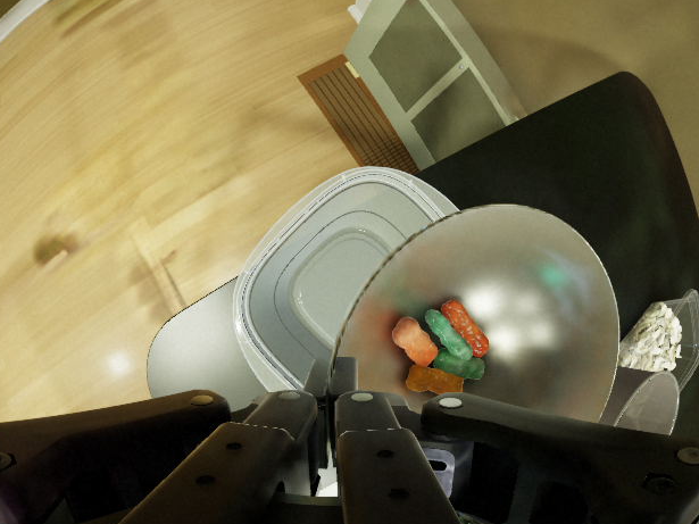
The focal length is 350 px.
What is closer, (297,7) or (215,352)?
(215,352)

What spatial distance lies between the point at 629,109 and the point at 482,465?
54.3 cm

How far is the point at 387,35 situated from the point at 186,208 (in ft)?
2.531

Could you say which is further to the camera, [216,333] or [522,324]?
[216,333]

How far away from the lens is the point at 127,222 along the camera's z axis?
942 mm

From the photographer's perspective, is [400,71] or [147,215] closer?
[400,71]

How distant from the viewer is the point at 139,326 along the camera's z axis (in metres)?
0.952

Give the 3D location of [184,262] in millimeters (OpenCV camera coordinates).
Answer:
(-497, 1, 972)

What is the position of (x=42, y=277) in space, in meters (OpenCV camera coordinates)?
(-1.081, 0.059, 0.892)

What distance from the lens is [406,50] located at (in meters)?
0.808

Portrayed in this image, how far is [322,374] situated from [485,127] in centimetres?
81.9

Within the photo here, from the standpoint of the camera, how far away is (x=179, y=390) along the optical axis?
0.283 m

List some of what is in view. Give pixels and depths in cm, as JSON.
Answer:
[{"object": "amber gummy sweet", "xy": [437, 382], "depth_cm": 15.4}, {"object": "red-orange gummy sweet", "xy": [452, 308], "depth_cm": 15.7}, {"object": "light orange gummy sweet", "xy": [422, 344], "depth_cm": 15.2}, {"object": "dark green gummy sweet", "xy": [446, 360], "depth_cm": 15.8}]

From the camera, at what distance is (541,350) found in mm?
151

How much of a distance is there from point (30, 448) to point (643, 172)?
59.1 centimetres

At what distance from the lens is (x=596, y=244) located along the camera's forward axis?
343 mm

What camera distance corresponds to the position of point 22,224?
87.3cm

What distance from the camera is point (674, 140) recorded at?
37.7 centimetres
